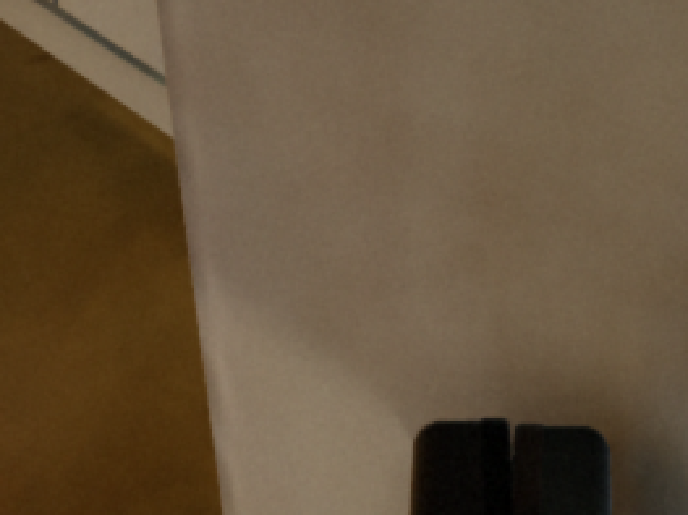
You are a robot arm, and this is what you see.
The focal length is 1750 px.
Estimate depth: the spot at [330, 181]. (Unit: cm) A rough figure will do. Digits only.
14

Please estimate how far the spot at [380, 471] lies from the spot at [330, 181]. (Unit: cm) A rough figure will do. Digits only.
3

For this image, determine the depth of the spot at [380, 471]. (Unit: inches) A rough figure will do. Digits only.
6

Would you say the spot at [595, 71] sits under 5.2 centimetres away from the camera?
no

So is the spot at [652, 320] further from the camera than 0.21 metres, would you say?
no

